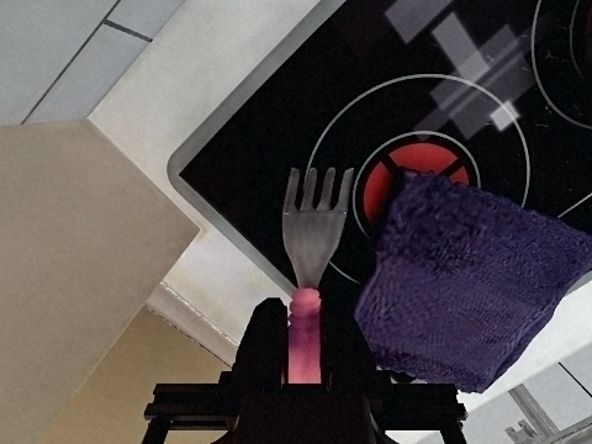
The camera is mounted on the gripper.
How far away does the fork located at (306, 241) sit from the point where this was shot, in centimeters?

roughly 12.8 centimeters

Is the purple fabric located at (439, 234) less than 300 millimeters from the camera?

yes

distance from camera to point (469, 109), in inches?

roughly 5.4 inches

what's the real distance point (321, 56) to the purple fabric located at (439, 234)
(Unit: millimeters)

roughly 94 millimeters

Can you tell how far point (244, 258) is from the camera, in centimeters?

roughly 17.0 centimeters

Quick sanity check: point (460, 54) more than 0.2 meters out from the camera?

no

